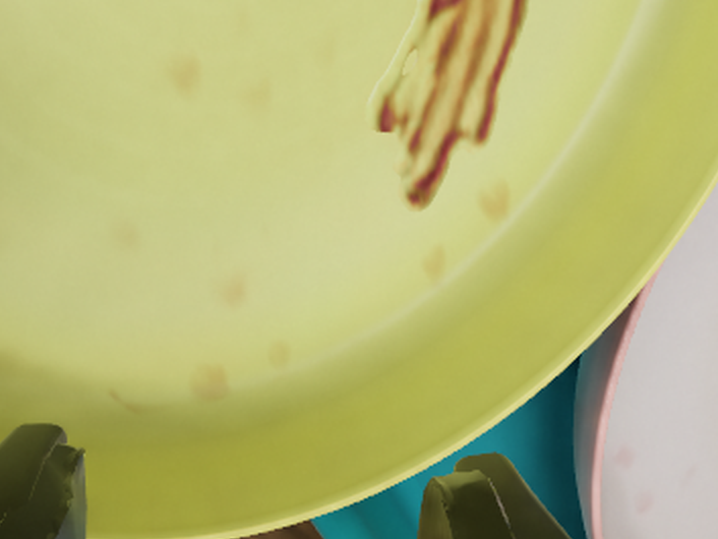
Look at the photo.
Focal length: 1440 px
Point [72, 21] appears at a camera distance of 18 cm.
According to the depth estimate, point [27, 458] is 9 cm from the camera.
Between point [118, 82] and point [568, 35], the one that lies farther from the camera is point [568, 35].
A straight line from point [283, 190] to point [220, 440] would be 4 cm long.
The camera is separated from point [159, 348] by 21 cm.
